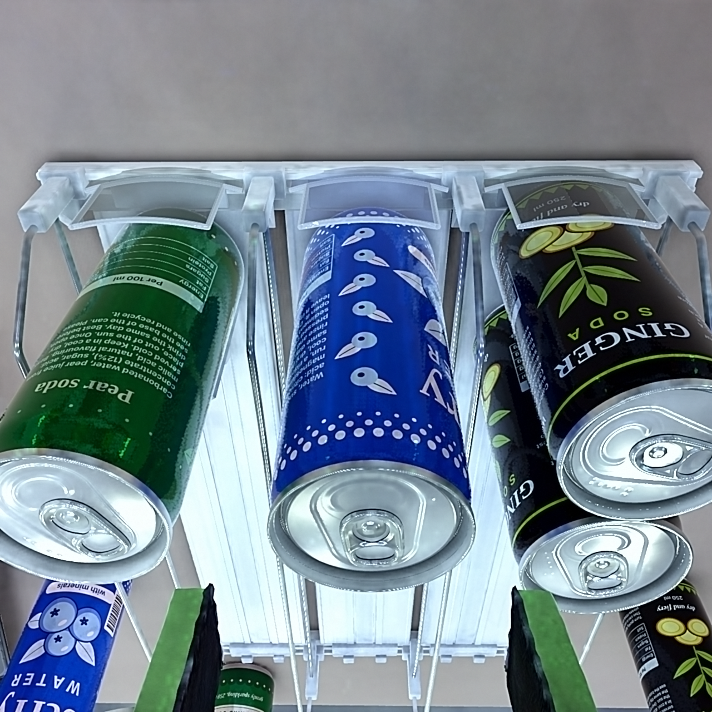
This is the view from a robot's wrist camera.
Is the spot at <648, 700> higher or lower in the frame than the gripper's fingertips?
The spot at <648, 700> is lower in the frame.

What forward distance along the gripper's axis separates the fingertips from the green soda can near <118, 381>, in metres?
Close to 0.043 metres.

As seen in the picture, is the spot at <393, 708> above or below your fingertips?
In the picture, the spot at <393, 708> is below the fingertips.

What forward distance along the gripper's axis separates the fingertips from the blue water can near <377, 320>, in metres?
Close to 0.067 metres.

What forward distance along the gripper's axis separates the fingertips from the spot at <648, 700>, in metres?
Close to 0.160 metres.

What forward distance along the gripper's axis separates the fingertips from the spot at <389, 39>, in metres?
Close to 0.138 metres.

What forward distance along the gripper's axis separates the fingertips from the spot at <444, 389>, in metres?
Close to 0.051 metres.

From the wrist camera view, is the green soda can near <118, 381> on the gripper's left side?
yes

